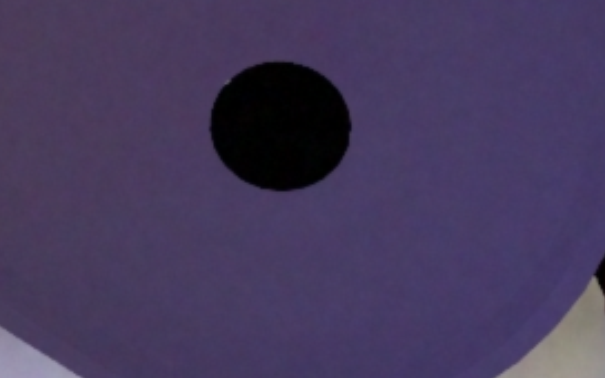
the point at (x=354, y=107) range from camera - 7.0 cm
the point at (x=159, y=127) range from camera - 7.2 cm
the point at (x=274, y=65) range from camera - 6.9 cm
the point at (x=588, y=319) range from camera - 10.2 cm
the point at (x=365, y=94) range from camera - 7.0 cm
the point at (x=405, y=45) range from camera - 6.9 cm
measured depth of the point at (x=319, y=1) - 6.8 cm
estimated 3D distance, the point at (x=354, y=107) to the point at (x=405, y=45) - 0.5 cm
